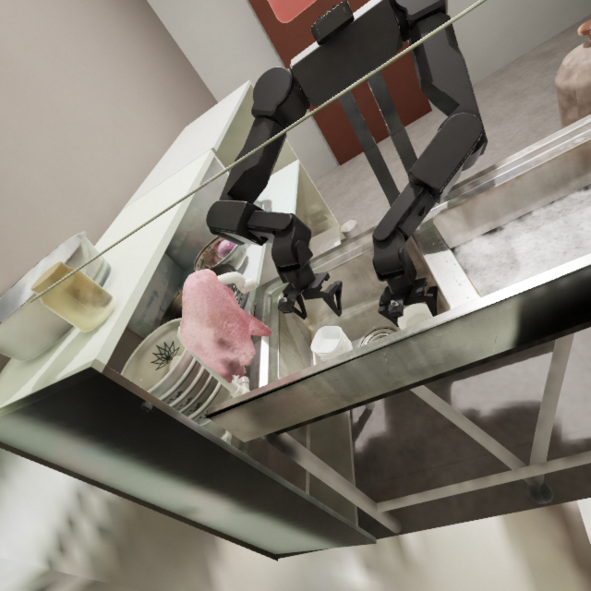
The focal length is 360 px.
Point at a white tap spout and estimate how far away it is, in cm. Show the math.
Position in the image: (250, 284)
Opposite edges: (218, 275), (256, 288)
Apparent span = √((256 - 218)² + (288 - 275)²) = 40 px
Real span ≈ 7.6 cm
Distance from the camera = focal length · real span / apparent span = 360 · 7.6 / 40 = 68.4 cm
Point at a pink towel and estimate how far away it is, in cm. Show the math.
Position in the image: (219, 334)
Opposite edges: (182, 292), (251, 361)
Apparent span = √((251 - 182)² + (361 - 292)²) = 98 px
Real span ≈ 18.0 cm
Distance from the camera = focal length · real span / apparent span = 360 · 18.0 / 98 = 66.1 cm
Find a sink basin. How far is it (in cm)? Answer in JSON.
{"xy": [527, 197], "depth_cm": 86.2}
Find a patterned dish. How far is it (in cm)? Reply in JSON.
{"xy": [204, 393], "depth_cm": 74.3}
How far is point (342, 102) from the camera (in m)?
1.076
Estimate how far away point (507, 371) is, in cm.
129.4
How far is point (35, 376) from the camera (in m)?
0.662
